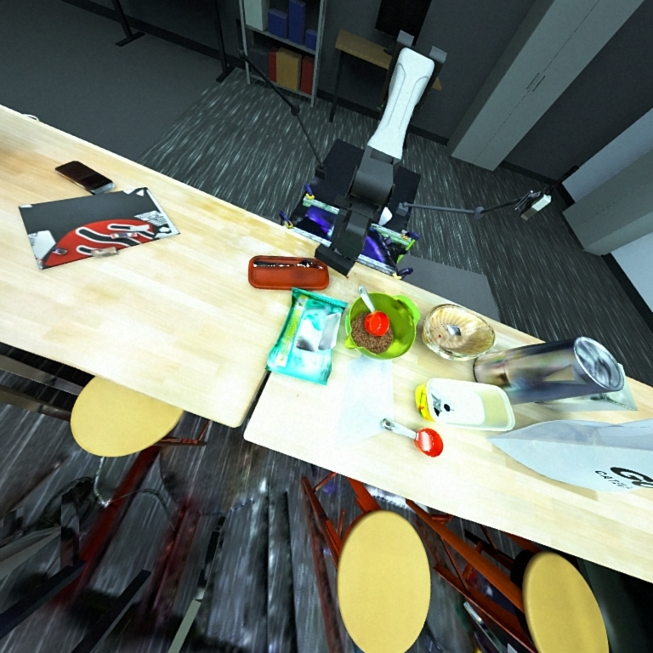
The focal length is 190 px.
dist the silver metal jug at (570, 368) to the light brown wicker basket at (463, 346)? No need to be exact. -> 20cm.
Are the camera and the translucent plastic bag at (626, 443) separated by more than 22cm? -> Yes.
what is distance of the light brown wicker basket at (463, 346) to the camera
No need to be exact. -> 57cm.
is the silver metal jug at (570, 368) closer than 90cm to the camera -> Yes.
is the spot at (121, 254) closer than 20cm to the camera -> No.
